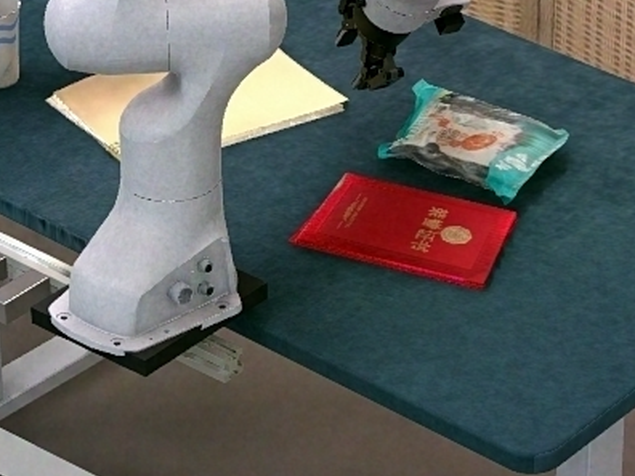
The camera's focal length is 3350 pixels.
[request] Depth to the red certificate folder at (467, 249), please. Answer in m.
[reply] Around 3.8m.
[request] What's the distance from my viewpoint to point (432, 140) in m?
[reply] Around 4.0m.
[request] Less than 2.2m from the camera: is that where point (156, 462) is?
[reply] Nope.
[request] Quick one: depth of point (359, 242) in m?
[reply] It's 3.9m away.
